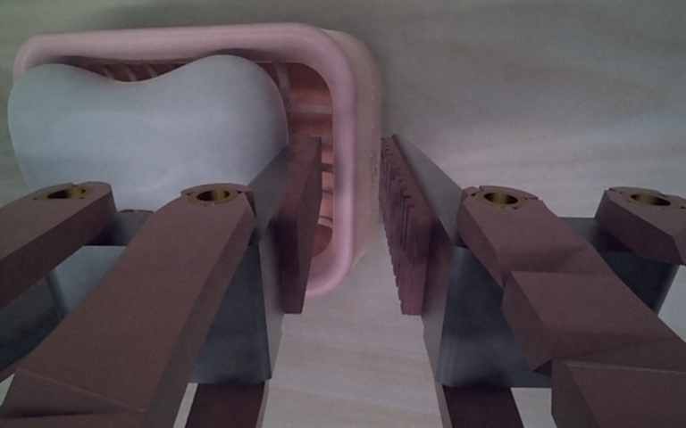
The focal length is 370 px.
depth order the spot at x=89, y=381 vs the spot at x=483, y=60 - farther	The spot at x=483, y=60.
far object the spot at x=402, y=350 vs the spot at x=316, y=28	The spot at x=402, y=350.
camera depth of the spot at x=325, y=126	133 mm.
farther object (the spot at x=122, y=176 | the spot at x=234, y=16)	The spot at x=234, y=16.
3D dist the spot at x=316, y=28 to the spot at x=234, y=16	53 mm.
